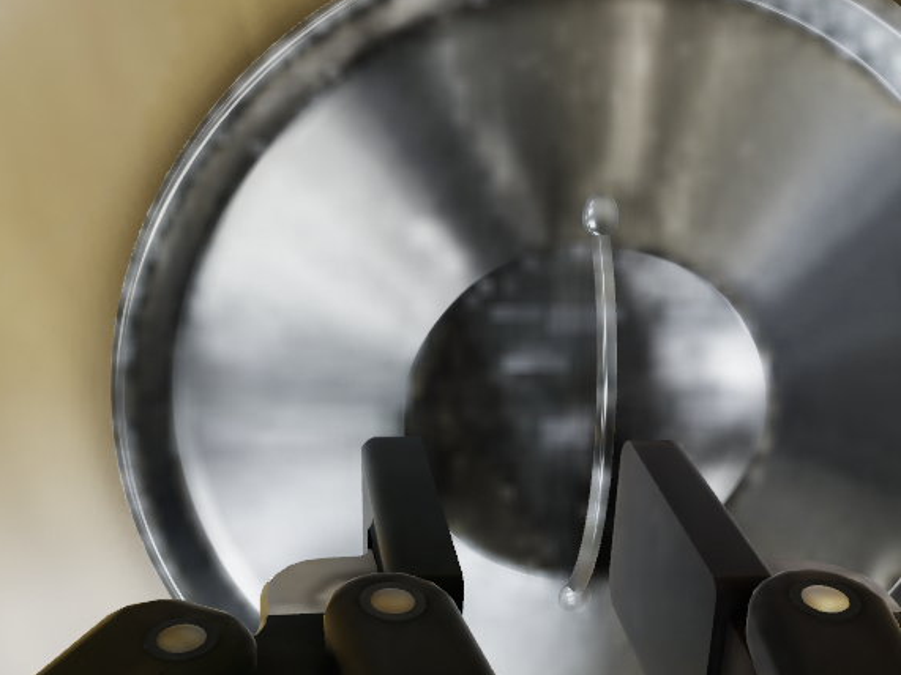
Operator: Does the end effector have to travel left to line up with point (748, 14)? Format: JSON
Robot: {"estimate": false}
Operator: Specify the displacement of the fingertips to point (534, 647), resolved along the gripper's left-right, up-down and forward-back axes. Measure in centimetres. Format: JSON Positive means left and up and forward.
Robot: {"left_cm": -0.6, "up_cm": -2.8, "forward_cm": 1.5}
Operator: How far must the end effector move forward until its tips are level with point (521, 194) in centimetres? Format: JSON
Robot: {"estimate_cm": 1.3}
Operator: What is the two-direction offset between the gripper axis and point (521, 194) in centimetres? Format: JSON Use signs: + is left and up.
Robot: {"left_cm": -0.1, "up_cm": 3.5}
Operator: How far does the arm still need to advance before the fingertips are even with point (748, 14) in centimetres? Format: JSON
Robot: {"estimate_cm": 1.6}
